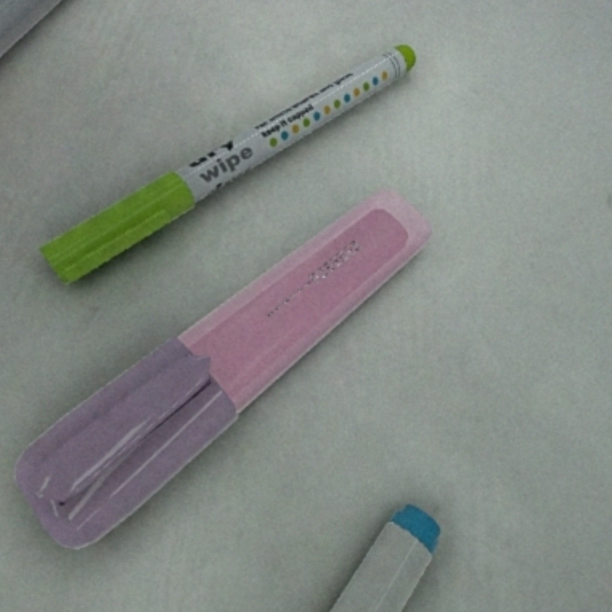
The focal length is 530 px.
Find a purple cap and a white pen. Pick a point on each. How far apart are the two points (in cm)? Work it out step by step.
Purple cap: pixel (66, 492), depth ~ 10.6 cm
White pen: pixel (381, 580), depth ~ 11.1 cm
Gap in the image plane ~ 6.7 cm
Depth gap = 11.1 - 10.6 = 0.5 cm
Straight-line distance = sqrt(gap in the image plane**2 + depth gap**2) = sqrt(6.7**2 + 0.5**2) = 6.7 cm
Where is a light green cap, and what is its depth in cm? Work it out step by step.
Position in the image: (132, 216)
Edge pixels: (51, 267), (186, 186)
Span in the image = sqrt((186 - 51)**2 + (267 - 186)**2) = 157 px
Real span ~ 4.2 cm
Depth = focal length * real span / span in the image = 530 * 4.2 / 157 = 14.2 cm
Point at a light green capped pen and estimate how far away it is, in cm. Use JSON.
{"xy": [261, 142], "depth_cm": 16.8}
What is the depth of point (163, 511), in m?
0.124
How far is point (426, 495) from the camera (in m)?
0.131
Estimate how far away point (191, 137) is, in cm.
18.0
